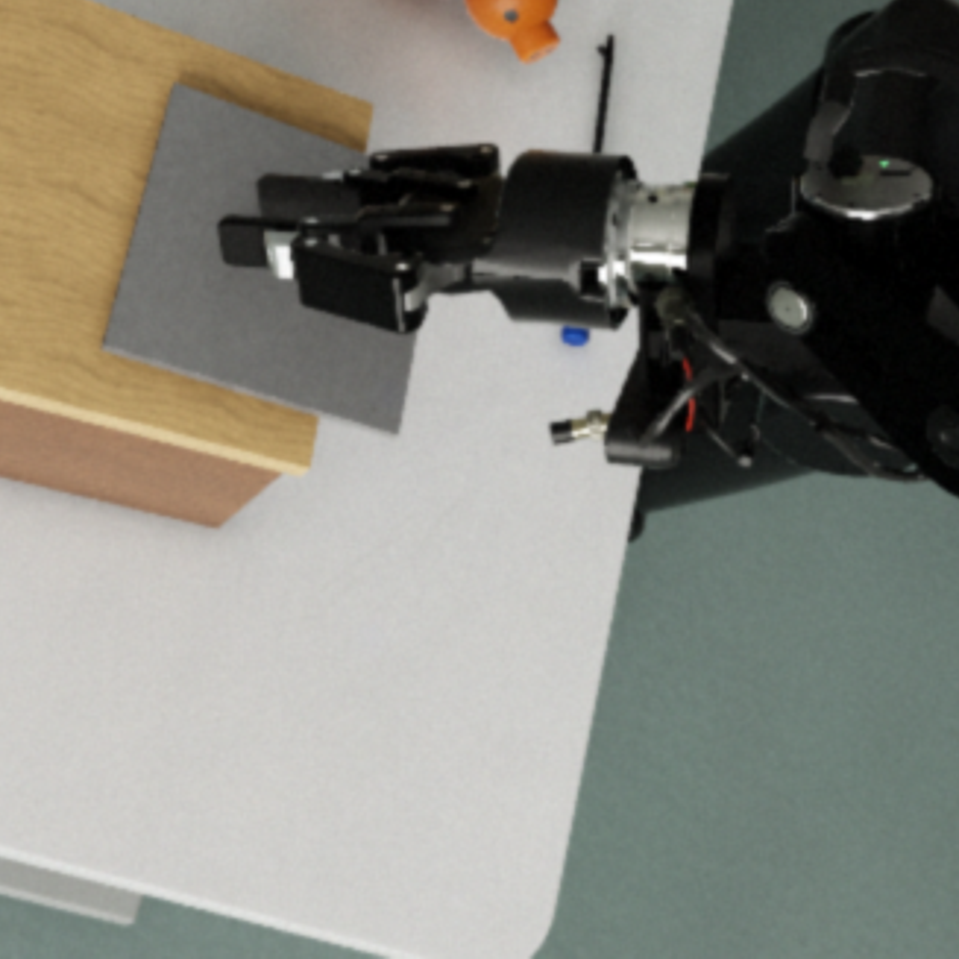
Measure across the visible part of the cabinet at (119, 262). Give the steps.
True size ≈ 23.0 cm
Edge pixels: (52, 489), (188, 35)
Size in the image = √((188 - 52)² + (489 - 35)²) = 474 px
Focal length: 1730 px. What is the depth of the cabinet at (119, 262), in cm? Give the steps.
Distance from the camera = focal length × true size / size in the image = 1730 × 23.0 / 474 = 83.9 cm
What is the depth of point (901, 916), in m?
1.927
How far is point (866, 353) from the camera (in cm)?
68.4
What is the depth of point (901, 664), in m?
2.045
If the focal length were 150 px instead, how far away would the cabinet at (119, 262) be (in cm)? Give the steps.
Distance from the camera = focal length × true size / size in the image = 150 × 23.0 / 474 = 7.3 cm
